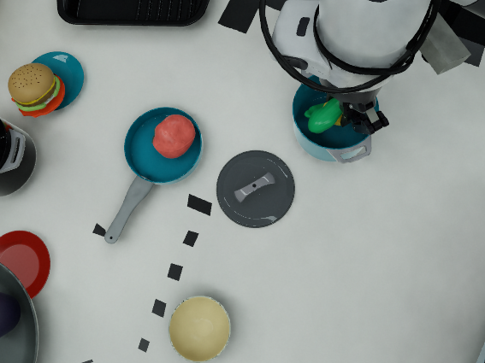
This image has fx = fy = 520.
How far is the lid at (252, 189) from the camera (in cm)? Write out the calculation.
Actual size ~ 11.1 cm
Opposite edges: (216, 189), (295, 189)
Apparent size = 295 - 216 = 79 px
Distance = focal length * actual size / apparent size = 520 * 11.1 / 79 = 73.1 cm
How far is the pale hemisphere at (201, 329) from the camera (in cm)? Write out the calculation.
Actual size ~ 7.9 cm
Opposite edges: (168, 329), (230, 329)
Apparent size = 230 - 168 = 62 px
Distance = focal length * actual size / apparent size = 520 * 7.9 / 62 = 66.3 cm
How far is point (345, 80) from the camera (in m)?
0.501
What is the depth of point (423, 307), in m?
0.676
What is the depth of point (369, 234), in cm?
71.1
